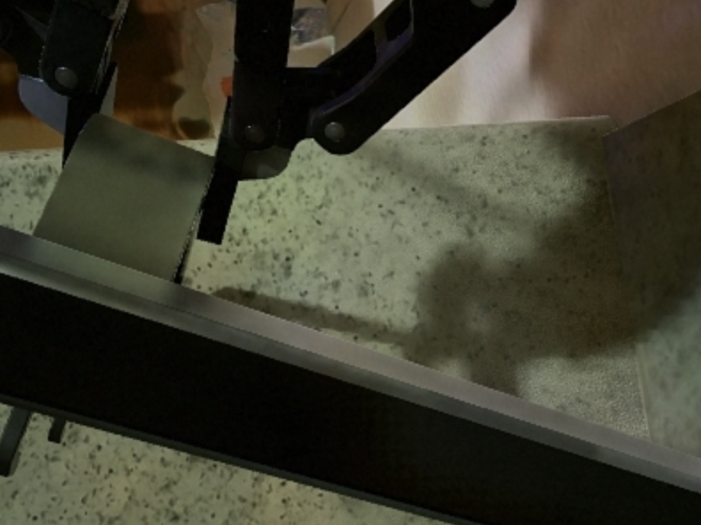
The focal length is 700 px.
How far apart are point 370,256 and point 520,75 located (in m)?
0.284

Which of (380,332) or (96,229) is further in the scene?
(380,332)

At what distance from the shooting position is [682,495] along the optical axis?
161mm

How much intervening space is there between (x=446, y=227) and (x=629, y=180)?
13.4cm

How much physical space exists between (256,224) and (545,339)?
0.679ft

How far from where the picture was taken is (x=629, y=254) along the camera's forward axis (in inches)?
18.89

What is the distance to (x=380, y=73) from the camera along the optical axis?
0.163 meters

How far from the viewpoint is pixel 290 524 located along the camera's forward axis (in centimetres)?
40.8

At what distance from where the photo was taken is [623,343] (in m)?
0.481

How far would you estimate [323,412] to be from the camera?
0.462ft

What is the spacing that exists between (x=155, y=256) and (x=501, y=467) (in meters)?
0.089

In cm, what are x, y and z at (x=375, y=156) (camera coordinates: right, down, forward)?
(1.6, -6.8, 45.0)

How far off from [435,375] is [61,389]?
78 millimetres

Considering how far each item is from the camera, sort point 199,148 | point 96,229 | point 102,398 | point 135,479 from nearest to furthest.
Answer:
point 102,398 → point 96,229 → point 135,479 → point 199,148

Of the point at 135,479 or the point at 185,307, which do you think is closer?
the point at 185,307

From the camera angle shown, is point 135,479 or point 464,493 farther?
point 135,479

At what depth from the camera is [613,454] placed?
157 millimetres

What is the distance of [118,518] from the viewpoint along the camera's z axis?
0.385m

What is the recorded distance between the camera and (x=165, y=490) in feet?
1.291

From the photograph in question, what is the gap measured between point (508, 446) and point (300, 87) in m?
0.100

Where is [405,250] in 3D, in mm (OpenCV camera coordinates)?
(36, -7, 447)

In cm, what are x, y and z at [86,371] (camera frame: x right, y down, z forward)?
(-4.8, 2.0, 13.0)

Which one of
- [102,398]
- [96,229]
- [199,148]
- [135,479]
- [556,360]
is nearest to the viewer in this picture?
[102,398]
